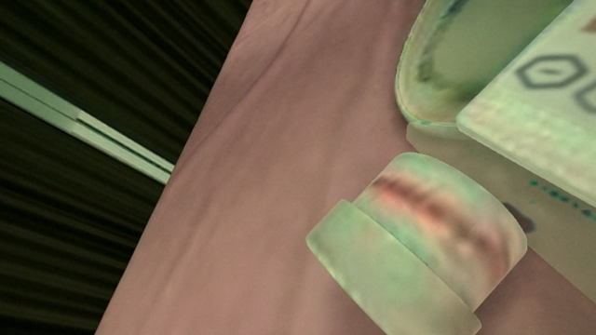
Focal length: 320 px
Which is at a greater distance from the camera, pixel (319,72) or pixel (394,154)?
pixel (319,72)
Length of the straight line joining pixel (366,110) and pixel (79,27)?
70 cm
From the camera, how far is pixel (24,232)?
50 cm
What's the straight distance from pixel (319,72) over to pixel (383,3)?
7 cm
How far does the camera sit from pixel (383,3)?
25 cm
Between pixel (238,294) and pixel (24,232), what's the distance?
51 cm
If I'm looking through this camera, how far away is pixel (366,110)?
19 cm
